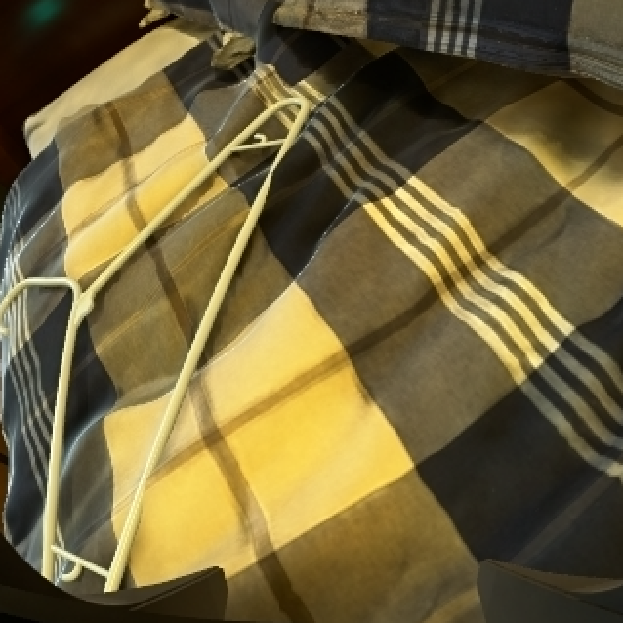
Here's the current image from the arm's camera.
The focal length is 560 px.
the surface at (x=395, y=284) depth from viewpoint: 11.8in
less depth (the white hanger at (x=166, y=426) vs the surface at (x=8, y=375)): The white hanger at (x=166, y=426)
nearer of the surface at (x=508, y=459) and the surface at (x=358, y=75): The surface at (x=508, y=459)
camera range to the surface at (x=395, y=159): 14.1in
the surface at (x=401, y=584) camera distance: 8.6in
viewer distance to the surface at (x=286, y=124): 16.9in
